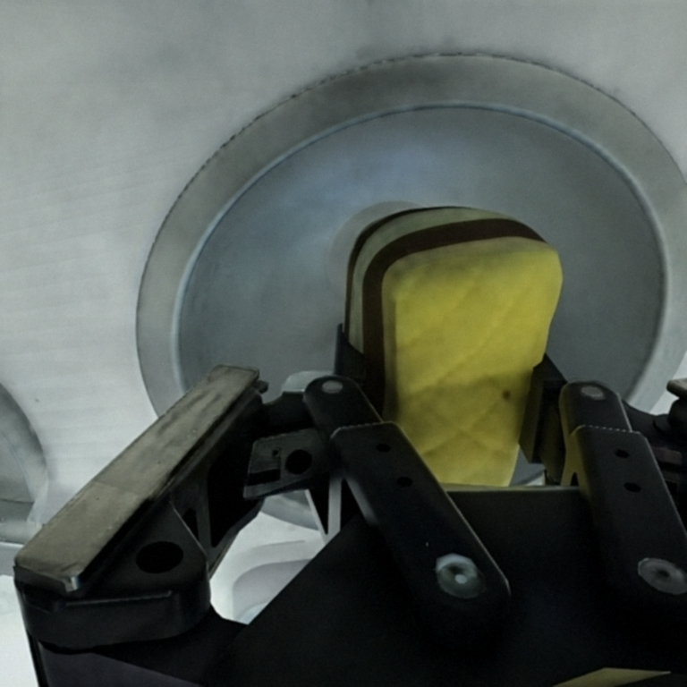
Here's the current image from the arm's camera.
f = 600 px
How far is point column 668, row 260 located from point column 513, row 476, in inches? Around 3.7 in, point to point.
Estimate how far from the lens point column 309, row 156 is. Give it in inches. Roughly 7.1 in from the viewpoint.
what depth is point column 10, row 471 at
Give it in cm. Somewhere near 17.7 cm.
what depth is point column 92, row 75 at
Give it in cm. Point column 92, row 75 sits about 13.0 cm away.
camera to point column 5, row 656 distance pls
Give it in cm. I'd estimate 25.0 cm.
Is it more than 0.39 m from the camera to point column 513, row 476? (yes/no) no
